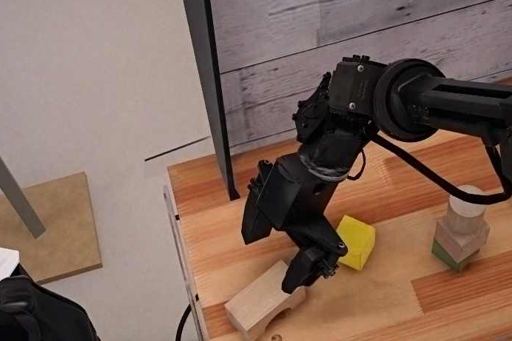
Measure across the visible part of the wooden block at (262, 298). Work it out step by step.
Actual size ≈ 3.2 cm
Opposite edges: (250, 283), (276, 315)
Size in the image = sqrt((276 - 250)^2 + (315 - 283)^2) = 41 px
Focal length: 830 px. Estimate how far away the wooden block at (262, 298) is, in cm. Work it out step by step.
Distance = focal length * actual size / size in the image = 830 * 3.2 / 41 = 64.8 cm
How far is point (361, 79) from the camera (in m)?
0.48
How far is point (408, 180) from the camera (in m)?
0.74
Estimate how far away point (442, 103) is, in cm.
42.0
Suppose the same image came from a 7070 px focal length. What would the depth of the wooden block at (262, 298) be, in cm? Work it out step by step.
Distance = focal length * actual size / size in the image = 7070 * 3.2 / 41 = 551.8 cm
